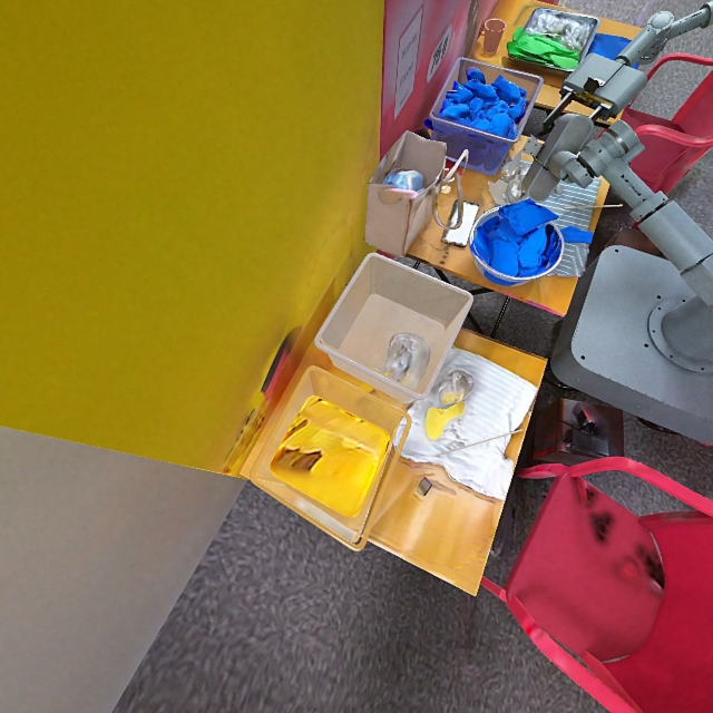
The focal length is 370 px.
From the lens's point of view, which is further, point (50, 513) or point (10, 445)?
point (50, 513)

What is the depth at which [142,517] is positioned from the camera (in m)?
0.826

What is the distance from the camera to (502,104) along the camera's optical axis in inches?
43.94

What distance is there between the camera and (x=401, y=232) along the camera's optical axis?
0.989m

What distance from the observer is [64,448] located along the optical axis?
552mm

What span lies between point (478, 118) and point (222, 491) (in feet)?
4.607

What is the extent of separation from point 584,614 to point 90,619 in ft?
3.792

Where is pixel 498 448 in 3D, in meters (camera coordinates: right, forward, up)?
(0.347, 0.915, -0.225)

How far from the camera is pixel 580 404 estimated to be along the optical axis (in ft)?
4.131

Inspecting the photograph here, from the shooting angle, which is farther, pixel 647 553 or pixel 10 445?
pixel 647 553

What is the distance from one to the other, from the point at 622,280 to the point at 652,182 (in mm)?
570

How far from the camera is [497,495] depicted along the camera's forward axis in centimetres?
87.5

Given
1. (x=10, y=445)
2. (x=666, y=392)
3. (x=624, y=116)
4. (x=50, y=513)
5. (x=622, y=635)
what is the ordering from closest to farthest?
1. (x=10, y=445)
2. (x=50, y=513)
3. (x=622, y=635)
4. (x=666, y=392)
5. (x=624, y=116)

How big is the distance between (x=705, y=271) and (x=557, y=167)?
0.295m

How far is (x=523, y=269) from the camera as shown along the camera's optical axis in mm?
996

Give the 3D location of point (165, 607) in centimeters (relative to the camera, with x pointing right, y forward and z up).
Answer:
(-59.7, 117.0, -78.5)

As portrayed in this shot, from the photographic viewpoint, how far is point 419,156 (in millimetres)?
1015
